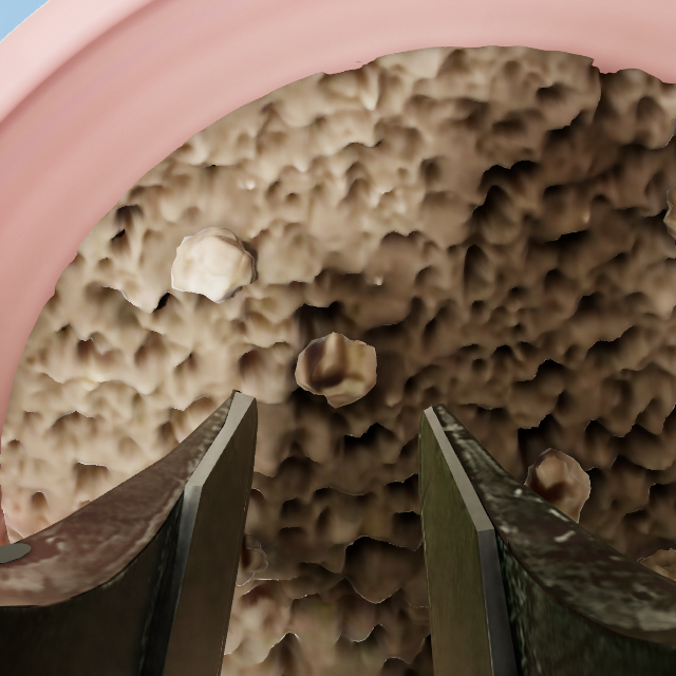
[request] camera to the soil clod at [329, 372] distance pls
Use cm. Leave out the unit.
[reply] 16.4
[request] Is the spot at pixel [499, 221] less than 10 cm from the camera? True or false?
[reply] false
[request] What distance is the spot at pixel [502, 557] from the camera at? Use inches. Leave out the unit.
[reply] 3.3
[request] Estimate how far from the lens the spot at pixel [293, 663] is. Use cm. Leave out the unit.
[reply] 19.4
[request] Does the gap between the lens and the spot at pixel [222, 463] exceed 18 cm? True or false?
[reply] false
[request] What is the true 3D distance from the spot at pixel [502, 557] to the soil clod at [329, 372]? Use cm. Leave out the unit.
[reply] 8.5
